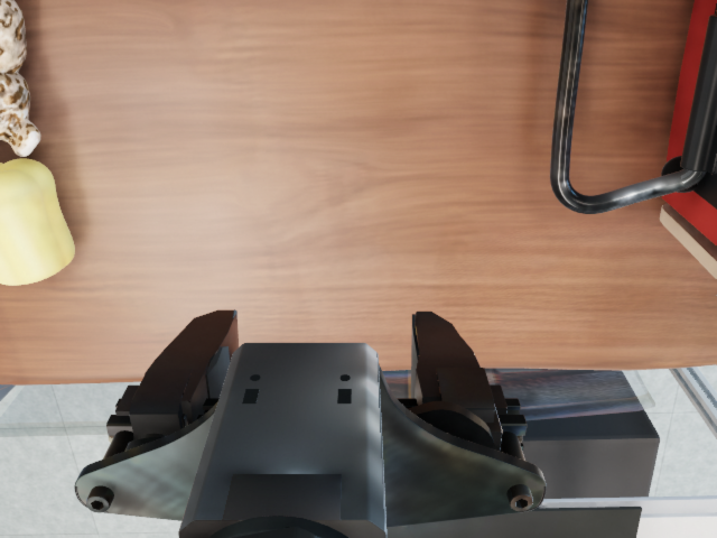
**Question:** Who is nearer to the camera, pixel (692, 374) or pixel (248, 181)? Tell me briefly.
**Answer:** That would be pixel (248, 181).

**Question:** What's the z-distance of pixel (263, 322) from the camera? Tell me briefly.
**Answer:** Pixel (263, 322) sits about 361 mm away.

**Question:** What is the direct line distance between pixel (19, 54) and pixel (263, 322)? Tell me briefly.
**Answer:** The distance is about 172 mm.

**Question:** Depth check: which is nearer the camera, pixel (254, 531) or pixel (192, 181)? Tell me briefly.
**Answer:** That's pixel (254, 531).

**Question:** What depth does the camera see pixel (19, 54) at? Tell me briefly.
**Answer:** 284 mm.

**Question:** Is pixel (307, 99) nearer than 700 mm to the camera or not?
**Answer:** Yes

